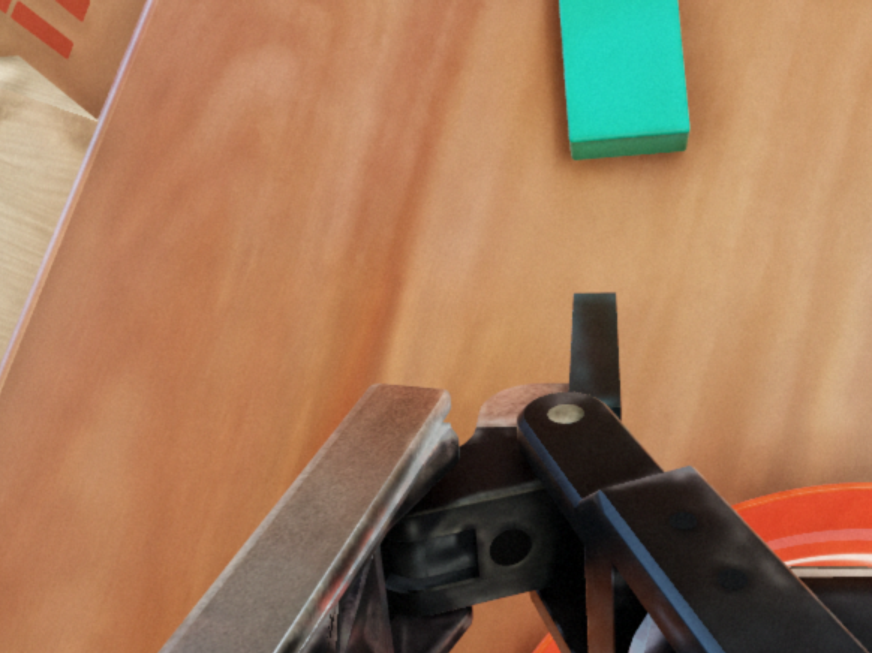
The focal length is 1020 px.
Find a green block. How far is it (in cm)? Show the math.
Location: (636, 101)
Edges: (565, 80), (684, 71)
Size in the image = sqrt((684 - 565)^2 + (80 - 71)^2) = 119 px
True size ≈ 2.9 cm
Depth = focal length * true size / size in the image = 1020 * 2.9 / 119 = 24.9 cm
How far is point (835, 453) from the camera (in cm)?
24.4
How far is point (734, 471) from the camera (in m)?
0.245
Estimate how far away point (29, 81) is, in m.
0.262
